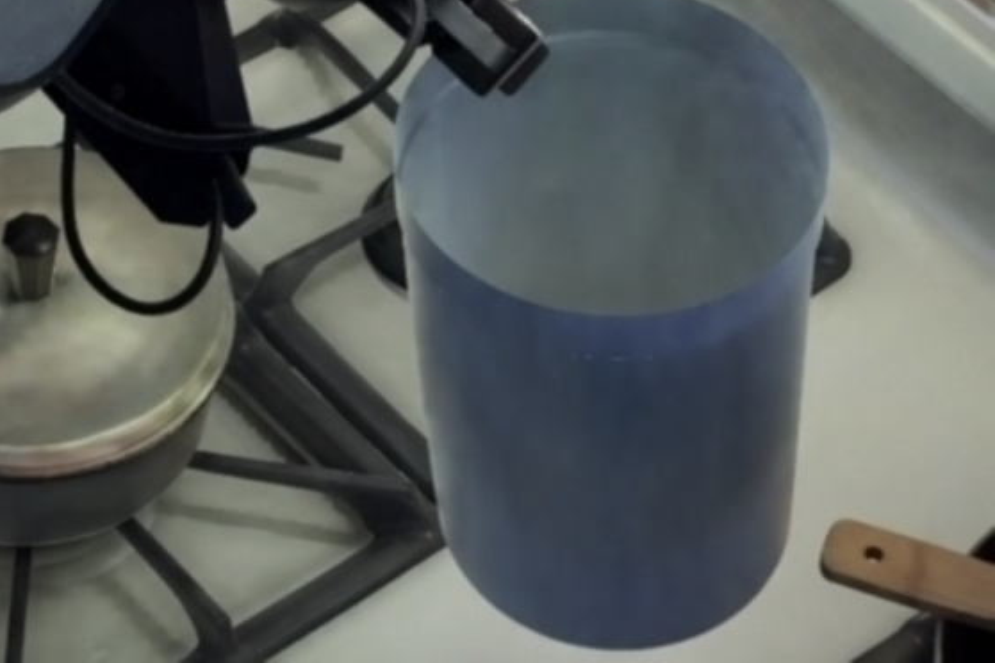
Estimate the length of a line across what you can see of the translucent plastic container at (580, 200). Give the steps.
Physical size ≈ 12.8 cm
Opposite edges: (412, 317), (807, 317)
Size in pixels = 807 - 412 = 395 px
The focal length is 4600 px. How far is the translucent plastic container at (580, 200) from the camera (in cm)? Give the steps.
Distance from the camera = focal length * physical size / size in pixels = 4600 * 12.8 / 395 = 149.1 cm
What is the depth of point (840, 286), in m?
1.938
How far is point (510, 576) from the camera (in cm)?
156.8
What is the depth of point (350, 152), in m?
2.001
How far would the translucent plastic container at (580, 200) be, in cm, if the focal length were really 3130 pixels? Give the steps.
Distance from the camera = focal length * physical size / size in pixels = 3130 * 12.8 / 395 = 101.4 cm
